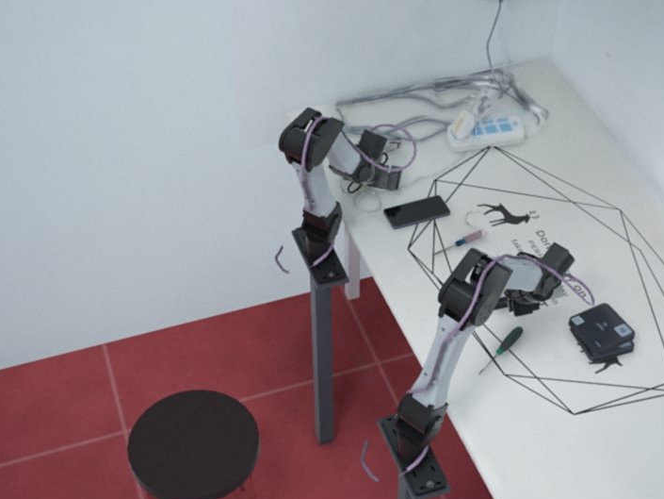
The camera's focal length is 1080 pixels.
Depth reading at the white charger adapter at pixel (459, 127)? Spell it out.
two hundred ninety centimetres
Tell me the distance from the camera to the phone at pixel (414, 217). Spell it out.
two hundred seventy-three centimetres
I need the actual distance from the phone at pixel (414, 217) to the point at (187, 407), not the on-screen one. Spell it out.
seventy-four centimetres
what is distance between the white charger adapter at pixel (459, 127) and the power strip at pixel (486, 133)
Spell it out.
eight centimetres
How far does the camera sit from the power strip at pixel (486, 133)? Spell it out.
two hundred ninety-three centimetres
